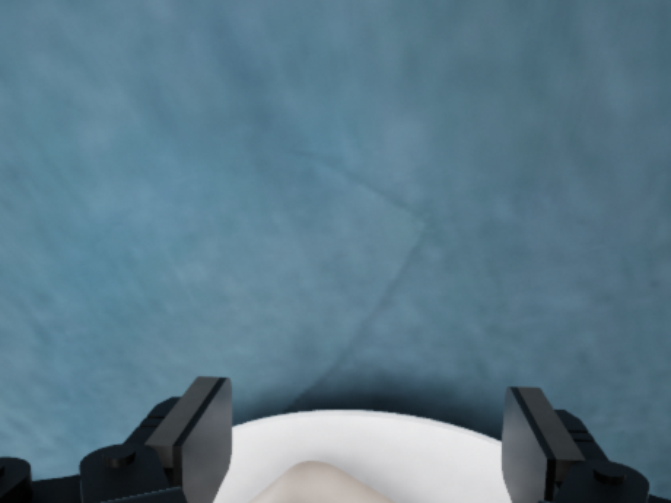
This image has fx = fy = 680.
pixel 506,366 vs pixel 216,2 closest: Pixel 216,2.
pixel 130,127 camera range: 19.9 centimetres.
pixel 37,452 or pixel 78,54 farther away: Pixel 37,452.
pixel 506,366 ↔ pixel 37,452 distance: 20.2 centimetres.
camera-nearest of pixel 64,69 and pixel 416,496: Pixel 64,69.
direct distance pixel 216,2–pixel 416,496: 19.6 centimetres.
